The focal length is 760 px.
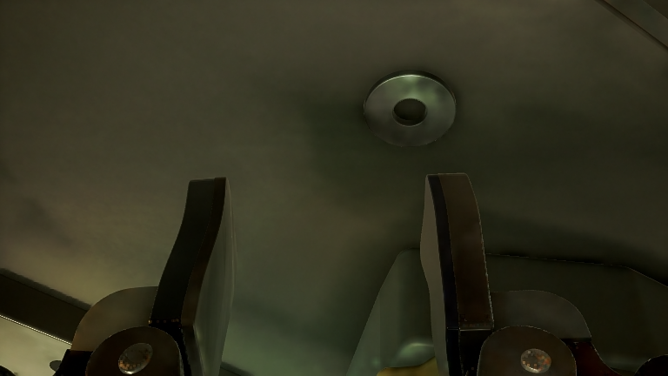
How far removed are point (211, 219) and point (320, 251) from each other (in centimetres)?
7.2

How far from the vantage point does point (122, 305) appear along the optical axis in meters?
0.11

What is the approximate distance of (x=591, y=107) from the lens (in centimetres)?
15.9

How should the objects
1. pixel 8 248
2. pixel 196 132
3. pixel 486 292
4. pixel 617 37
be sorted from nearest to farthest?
pixel 486 292
pixel 617 37
pixel 196 132
pixel 8 248

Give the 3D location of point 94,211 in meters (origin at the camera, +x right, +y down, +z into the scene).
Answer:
(-0.059, 0.006, 0.186)

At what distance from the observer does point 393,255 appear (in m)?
0.19

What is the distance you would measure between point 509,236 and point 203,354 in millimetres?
99

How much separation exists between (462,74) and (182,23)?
0.186 feet

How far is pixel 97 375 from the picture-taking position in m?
0.10

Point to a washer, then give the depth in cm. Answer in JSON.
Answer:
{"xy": [427, 130], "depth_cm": 16.2}

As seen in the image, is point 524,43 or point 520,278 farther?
point 520,278

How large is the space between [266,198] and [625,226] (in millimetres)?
86

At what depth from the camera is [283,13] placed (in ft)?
0.48

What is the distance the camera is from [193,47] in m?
0.15

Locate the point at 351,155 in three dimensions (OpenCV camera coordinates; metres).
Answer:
(0.004, -0.007, 0.170)

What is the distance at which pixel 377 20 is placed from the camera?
0.15 m

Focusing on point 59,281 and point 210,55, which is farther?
point 59,281

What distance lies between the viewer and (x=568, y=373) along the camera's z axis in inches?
3.76
